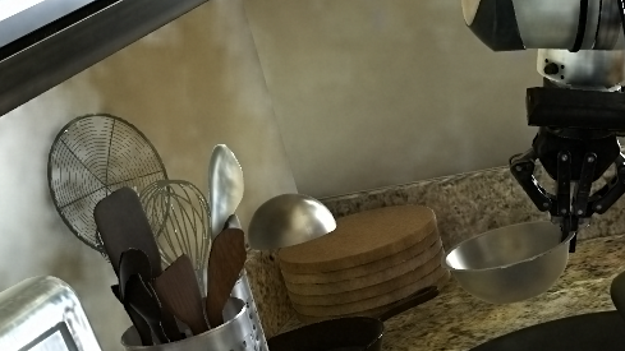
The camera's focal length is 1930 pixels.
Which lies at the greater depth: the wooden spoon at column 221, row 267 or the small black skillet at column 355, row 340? It's the small black skillet.
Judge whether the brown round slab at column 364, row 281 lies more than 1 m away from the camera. yes
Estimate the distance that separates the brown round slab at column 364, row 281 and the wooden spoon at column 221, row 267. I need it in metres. 0.43 m
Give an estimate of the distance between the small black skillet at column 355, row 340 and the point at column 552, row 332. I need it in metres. About 0.35 m apart.
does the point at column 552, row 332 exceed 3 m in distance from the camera no
